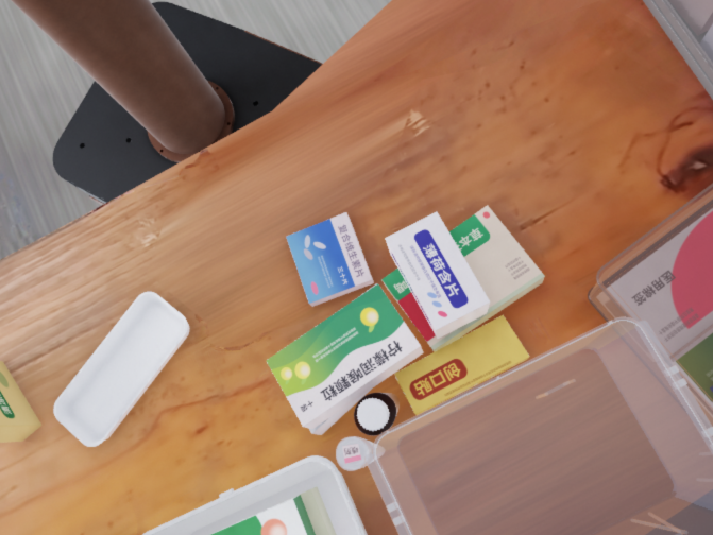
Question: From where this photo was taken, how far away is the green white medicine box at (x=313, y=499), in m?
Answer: The camera is 0.693 metres from the green white medicine box at (x=313, y=499).

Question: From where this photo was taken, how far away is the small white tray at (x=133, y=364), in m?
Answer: The camera is 0.790 metres from the small white tray at (x=133, y=364).

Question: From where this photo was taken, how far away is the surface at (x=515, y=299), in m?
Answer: The camera is 0.738 metres from the surface at (x=515, y=299).

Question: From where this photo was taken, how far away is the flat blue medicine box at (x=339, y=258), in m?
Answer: The camera is 0.764 metres from the flat blue medicine box at (x=339, y=258).

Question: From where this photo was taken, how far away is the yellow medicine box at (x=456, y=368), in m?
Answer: The camera is 0.714 metres from the yellow medicine box at (x=456, y=368).

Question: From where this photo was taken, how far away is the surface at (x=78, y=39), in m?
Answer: The camera is 0.953 metres from the surface at (x=78, y=39).

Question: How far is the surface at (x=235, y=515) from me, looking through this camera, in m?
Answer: It's roughly 0.734 metres from the lens.

